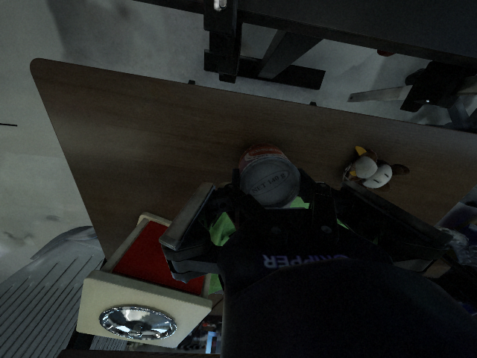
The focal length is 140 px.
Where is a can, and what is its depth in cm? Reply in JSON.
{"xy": [254, 153], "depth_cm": 15.7}
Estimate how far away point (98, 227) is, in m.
0.265
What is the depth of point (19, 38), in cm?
68.1
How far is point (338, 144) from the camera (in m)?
0.200
